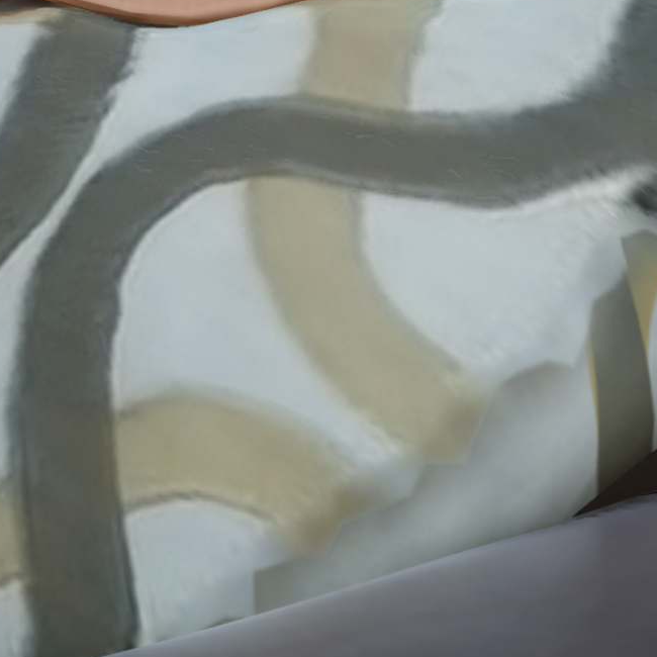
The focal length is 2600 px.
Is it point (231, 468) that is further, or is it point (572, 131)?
point (572, 131)

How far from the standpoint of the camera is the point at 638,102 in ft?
1.74

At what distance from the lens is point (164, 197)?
50.8 cm

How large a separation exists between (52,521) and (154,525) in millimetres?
20

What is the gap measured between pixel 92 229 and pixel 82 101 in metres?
0.03

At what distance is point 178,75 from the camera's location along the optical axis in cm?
53.2

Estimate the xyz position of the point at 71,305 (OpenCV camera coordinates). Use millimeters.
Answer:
(-49, -4, 499)

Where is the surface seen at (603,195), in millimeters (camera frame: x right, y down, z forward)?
(54, -26, 513)

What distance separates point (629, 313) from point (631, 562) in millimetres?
69

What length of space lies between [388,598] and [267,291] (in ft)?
0.32

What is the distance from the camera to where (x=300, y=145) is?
0.52 meters

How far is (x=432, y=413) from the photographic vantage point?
0.48m

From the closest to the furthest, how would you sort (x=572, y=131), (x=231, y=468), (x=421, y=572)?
1. (x=421, y=572)
2. (x=231, y=468)
3. (x=572, y=131)

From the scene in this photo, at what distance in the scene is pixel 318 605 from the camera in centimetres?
41.5

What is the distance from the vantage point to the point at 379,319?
49.3 centimetres

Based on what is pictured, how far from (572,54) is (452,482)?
105 millimetres

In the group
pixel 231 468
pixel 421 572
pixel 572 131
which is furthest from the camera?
pixel 572 131

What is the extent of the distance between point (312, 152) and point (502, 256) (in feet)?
0.14

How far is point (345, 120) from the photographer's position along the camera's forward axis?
520 mm

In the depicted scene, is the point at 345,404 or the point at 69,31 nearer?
the point at 345,404

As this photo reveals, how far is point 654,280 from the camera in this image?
0.51 m

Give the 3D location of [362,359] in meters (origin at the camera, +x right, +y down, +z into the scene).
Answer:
(0.006, 0.006, 0.489)
